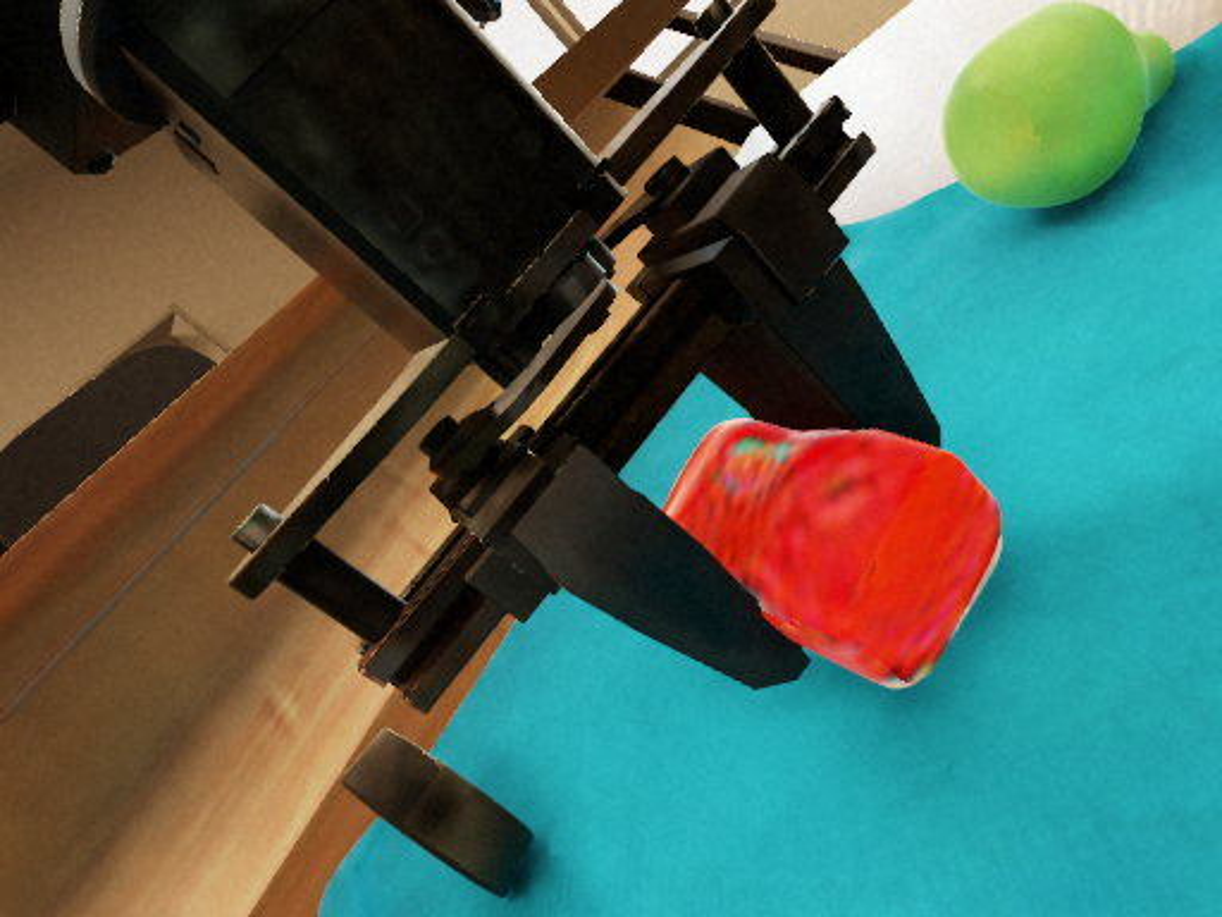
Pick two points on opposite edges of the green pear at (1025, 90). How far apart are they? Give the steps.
Actual size: about 4.0 cm
Endpoints: (968, 57), (1131, 152)
Size in the image = sqrt((1131 - 968)^2 + (152 - 57)^2) = 189 px
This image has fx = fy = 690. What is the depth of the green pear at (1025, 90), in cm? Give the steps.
Distance = focal length * actual size / size in the image = 690 * 4.0 / 189 = 14.6 cm
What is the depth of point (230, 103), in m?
0.068
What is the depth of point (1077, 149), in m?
0.146
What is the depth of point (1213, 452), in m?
0.097
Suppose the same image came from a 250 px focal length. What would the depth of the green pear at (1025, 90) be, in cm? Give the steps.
Distance = focal length * actual size / size in the image = 250 * 4.0 / 189 = 5.3 cm
